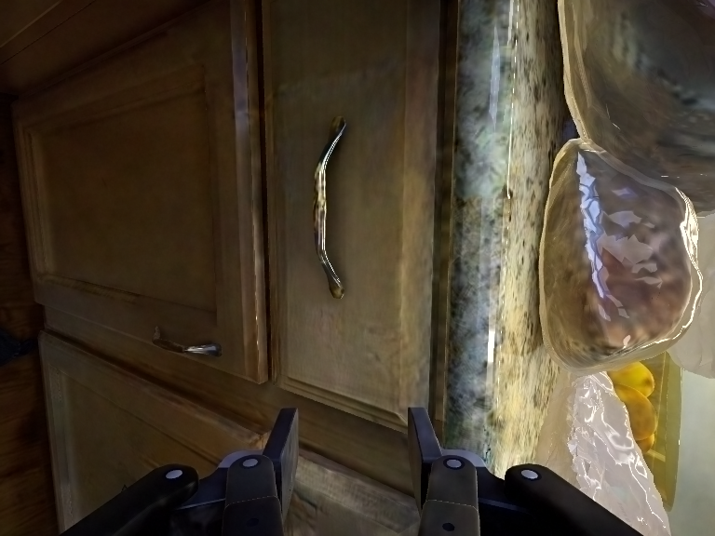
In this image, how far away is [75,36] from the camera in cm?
44.6

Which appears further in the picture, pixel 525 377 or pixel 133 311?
pixel 133 311

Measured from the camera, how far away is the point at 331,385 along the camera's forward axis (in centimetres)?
31.1

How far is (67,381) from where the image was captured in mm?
662

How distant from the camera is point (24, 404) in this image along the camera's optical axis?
2.635 ft

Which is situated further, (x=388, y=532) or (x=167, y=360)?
(x=167, y=360)

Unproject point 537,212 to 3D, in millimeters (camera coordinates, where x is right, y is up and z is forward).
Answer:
(120, 37, 269)

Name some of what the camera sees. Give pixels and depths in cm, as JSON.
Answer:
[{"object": "drawer", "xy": [351, 274], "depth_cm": 28.8}, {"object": "cabinet door", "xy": [135, 250], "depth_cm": 48.1}]

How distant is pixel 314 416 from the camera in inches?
13.96

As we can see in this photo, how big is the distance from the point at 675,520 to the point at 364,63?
0.957 meters

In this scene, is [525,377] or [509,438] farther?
[525,377]

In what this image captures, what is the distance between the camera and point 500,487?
109 millimetres

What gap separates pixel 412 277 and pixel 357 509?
18.8cm

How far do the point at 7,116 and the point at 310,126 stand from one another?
781mm

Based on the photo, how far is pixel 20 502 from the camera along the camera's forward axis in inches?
31.93

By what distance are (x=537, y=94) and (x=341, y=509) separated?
328 millimetres

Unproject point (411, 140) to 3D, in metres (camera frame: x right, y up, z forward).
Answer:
(0.033, 0.080, 0.251)

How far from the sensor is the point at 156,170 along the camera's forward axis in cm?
43.3
